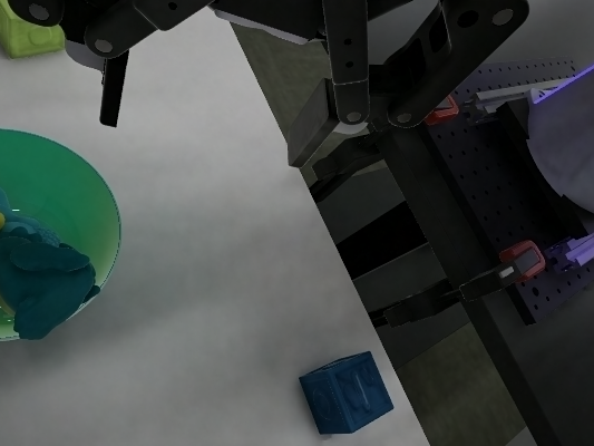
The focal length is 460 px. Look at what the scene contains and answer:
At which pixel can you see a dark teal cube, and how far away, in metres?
(364,396), 0.416 metres

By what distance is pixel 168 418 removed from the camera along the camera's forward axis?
1.246ft

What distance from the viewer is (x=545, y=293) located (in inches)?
19.68

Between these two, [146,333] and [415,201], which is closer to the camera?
[146,333]

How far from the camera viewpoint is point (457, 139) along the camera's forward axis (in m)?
0.535

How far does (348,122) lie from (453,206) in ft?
1.175

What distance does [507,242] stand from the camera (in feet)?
1.652

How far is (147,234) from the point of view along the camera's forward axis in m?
0.433

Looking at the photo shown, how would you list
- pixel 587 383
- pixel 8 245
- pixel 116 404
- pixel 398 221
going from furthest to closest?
pixel 398 221, pixel 587 383, pixel 116 404, pixel 8 245

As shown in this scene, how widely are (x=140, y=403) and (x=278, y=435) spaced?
0.417 feet

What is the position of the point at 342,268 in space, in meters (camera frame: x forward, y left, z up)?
(0.530, -0.052, -0.051)

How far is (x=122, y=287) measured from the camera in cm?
40.3

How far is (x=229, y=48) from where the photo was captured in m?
0.581

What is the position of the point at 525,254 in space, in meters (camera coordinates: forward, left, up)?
(0.461, -0.221, -0.031)

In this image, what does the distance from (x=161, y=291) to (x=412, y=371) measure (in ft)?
3.963

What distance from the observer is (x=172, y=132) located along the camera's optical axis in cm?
49.2

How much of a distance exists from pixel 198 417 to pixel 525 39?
2.455 ft

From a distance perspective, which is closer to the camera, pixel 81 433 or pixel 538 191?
pixel 81 433
